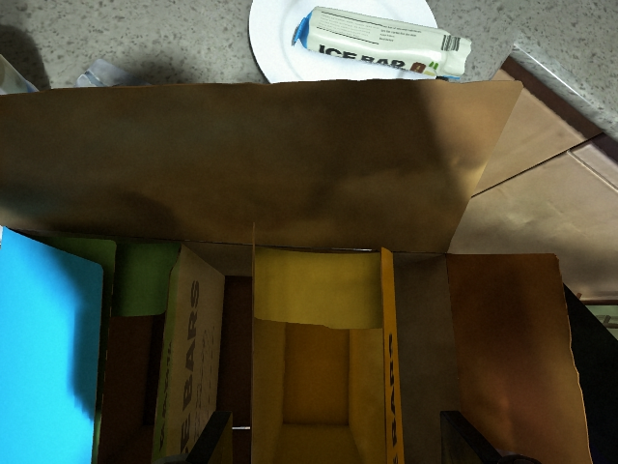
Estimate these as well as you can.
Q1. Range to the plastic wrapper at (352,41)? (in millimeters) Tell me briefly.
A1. In this image, the depth of the plastic wrapper at (352,41) is roughly 406 millimeters.

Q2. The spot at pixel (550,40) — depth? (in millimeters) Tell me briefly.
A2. The distance between the lens and the spot at pixel (550,40) is 500 millimeters.

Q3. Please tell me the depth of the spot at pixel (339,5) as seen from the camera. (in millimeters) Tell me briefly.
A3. In this image, the depth of the spot at pixel (339,5) is roughly 452 millimeters.

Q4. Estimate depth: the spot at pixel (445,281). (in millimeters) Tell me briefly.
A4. The z-distance from the camera to the spot at pixel (445,281) is 193 millimeters.

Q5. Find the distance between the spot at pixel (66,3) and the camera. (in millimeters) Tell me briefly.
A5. The spot at pixel (66,3) is at a depth of 404 millimeters.

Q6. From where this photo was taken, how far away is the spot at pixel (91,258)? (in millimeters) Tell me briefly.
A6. The camera sees the spot at pixel (91,258) at a depth of 157 millimeters.

